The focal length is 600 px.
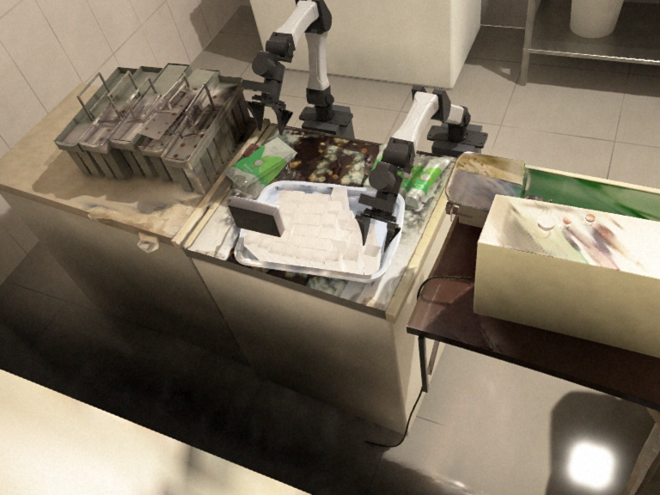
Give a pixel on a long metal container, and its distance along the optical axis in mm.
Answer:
[177, 99], 2080 mm

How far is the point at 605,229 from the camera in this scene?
117.8 centimetres

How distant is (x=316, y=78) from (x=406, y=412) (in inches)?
49.17

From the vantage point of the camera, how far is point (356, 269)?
167.7 centimetres

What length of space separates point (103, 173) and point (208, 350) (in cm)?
96.3

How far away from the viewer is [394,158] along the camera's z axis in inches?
61.51

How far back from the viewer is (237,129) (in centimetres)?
219.8

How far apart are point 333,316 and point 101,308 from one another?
1.651m

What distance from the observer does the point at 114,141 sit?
2.019 meters

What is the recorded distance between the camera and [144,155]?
6.655ft

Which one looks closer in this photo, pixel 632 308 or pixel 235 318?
pixel 632 308

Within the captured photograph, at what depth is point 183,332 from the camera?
2.724m

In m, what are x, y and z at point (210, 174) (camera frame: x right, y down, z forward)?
(-0.412, -0.254, 2.075)

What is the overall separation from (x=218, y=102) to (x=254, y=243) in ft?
2.167

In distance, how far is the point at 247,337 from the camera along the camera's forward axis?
2.322 m

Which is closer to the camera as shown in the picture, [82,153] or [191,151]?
[191,151]

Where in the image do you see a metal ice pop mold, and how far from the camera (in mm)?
(191, 170), 1979 mm

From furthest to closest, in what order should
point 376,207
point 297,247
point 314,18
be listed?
point 314,18 > point 297,247 > point 376,207

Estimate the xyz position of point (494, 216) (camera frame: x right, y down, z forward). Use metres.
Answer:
(0.341, -0.065, 1.244)

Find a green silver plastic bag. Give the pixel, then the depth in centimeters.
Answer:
[430,169], 192.4 centimeters
